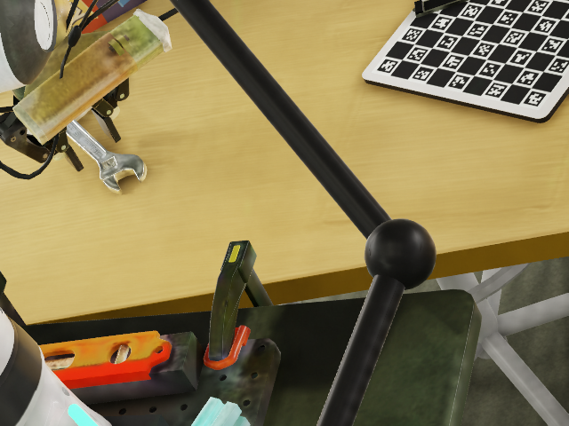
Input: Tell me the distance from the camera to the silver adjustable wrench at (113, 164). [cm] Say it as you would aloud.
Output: one hundred ninety-eight centimetres
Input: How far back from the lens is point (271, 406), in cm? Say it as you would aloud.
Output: one hundred fifty-nine centimetres
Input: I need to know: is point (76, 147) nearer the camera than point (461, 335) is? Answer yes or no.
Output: no
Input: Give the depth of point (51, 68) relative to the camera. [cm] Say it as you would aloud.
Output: one hundred eighty-two centimetres
